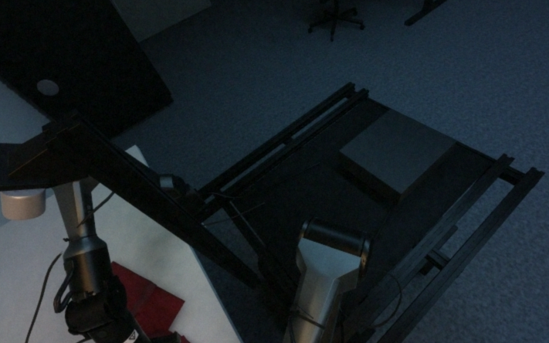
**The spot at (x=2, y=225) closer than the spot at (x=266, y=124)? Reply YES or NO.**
YES

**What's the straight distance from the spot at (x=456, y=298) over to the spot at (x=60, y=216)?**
1.74 m

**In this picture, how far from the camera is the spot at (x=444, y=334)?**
1.08 m

